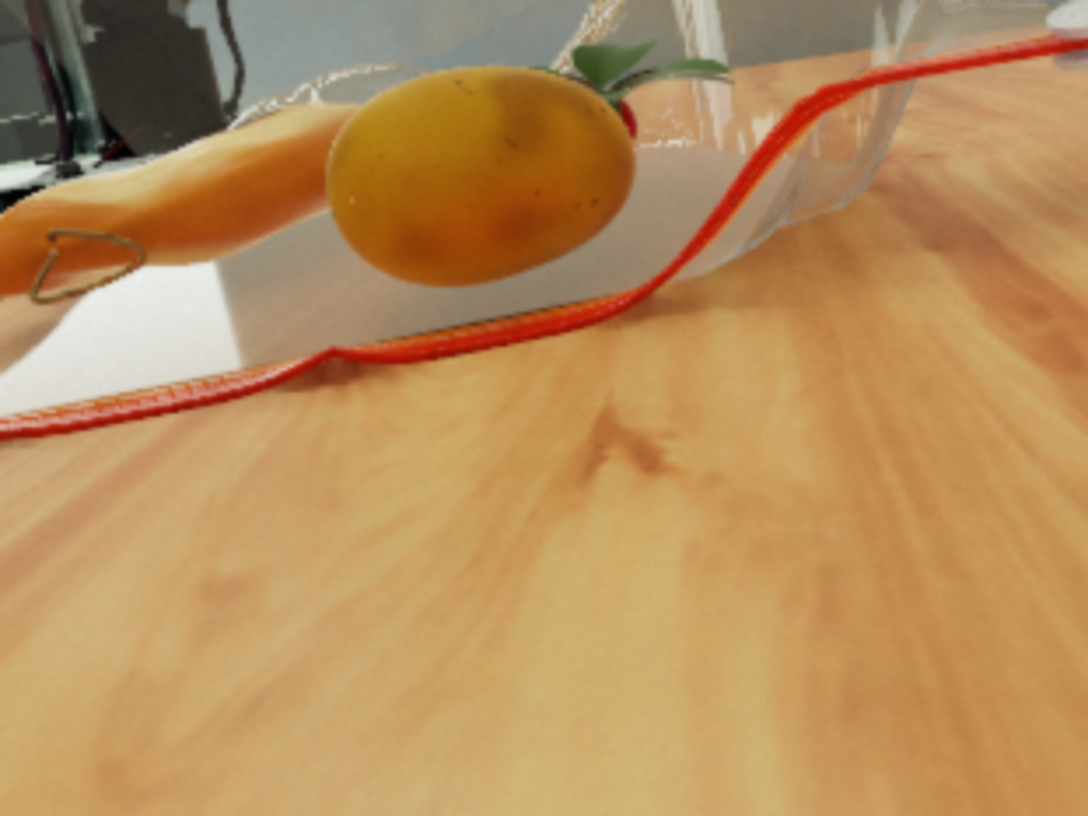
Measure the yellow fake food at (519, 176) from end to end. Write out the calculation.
Real size ≈ 6.7 cm
Edge pixels: (326, 176), (635, 176)
Size in the image = 635 − 326 = 309 px
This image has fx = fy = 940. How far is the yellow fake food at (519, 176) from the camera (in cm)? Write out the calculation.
Depth = focal length × real size ÷ size in the image = 940 × 6.7 ÷ 309 = 20.4 cm
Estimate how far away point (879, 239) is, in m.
0.201
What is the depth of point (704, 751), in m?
0.073
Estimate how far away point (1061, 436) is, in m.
0.111
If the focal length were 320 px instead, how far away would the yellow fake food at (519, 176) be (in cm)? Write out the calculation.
Depth = focal length × real size ÷ size in the image = 320 × 6.7 ÷ 309 = 6.9 cm
